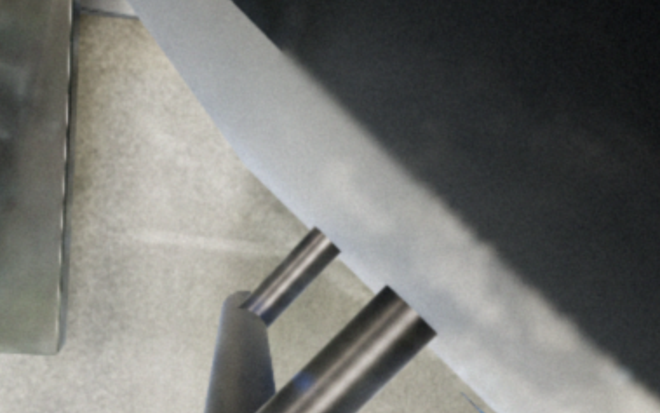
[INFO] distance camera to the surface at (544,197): 10.5 centimetres
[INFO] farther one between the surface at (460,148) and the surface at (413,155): the surface at (413,155)
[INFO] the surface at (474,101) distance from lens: 9.5 centimetres
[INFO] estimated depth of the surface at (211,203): 66.0 centimetres
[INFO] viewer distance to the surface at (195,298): 66.1 centimetres
